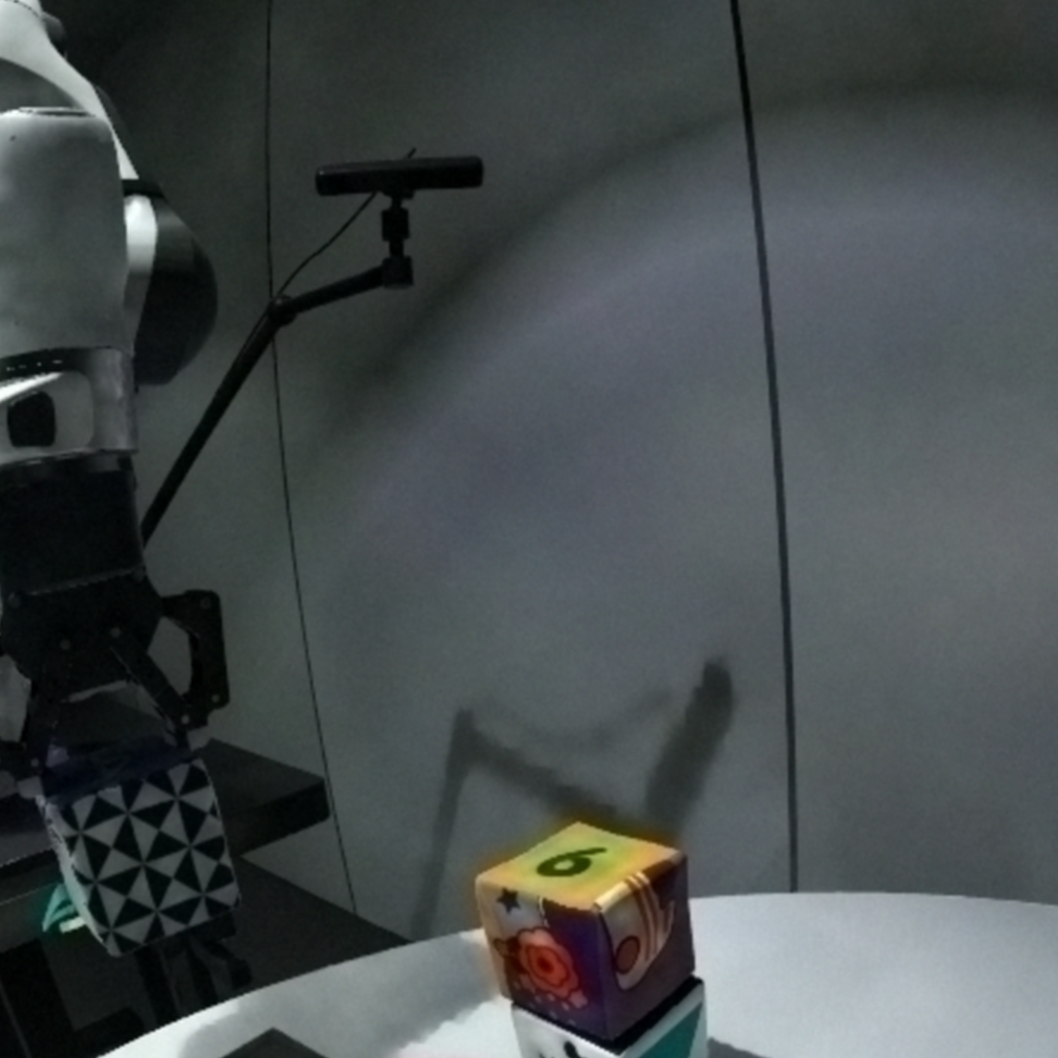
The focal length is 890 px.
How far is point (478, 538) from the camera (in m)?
1.538
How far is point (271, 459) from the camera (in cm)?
189.5
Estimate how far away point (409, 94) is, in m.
1.438
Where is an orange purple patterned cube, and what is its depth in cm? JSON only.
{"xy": [583, 963], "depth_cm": 38.6}
